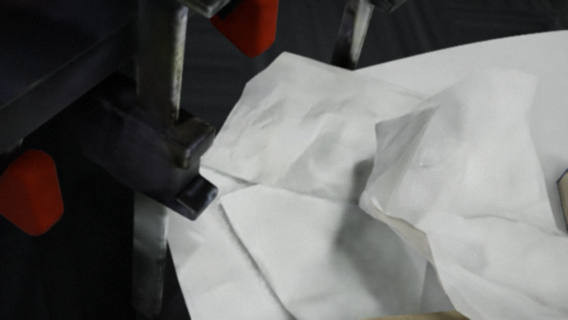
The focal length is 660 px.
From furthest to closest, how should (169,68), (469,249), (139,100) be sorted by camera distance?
(469,249) > (139,100) > (169,68)

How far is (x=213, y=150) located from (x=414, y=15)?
1539 mm

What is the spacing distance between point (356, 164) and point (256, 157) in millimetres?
59

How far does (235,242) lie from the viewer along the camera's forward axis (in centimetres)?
33.3

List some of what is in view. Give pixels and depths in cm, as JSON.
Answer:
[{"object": "crumpled white paper", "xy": [487, 163], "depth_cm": 38.7}]

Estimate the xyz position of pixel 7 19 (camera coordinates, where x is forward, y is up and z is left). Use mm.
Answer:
(215, 46, 90)

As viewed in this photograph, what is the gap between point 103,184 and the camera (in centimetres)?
52.1

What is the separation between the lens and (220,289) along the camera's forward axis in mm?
312

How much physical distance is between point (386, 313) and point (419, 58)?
0.696ft

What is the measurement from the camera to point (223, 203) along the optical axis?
1.119ft

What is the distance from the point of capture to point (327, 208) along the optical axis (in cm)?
35.8

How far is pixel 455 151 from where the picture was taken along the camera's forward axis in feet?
1.268

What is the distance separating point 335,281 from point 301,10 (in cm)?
147.4

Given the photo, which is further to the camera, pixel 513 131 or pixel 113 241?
pixel 113 241

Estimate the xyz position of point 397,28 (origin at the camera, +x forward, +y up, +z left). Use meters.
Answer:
(1.747, 0.348, -0.301)

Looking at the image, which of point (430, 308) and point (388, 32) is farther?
point (388, 32)

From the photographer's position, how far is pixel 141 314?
3.546ft

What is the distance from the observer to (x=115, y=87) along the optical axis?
257 millimetres
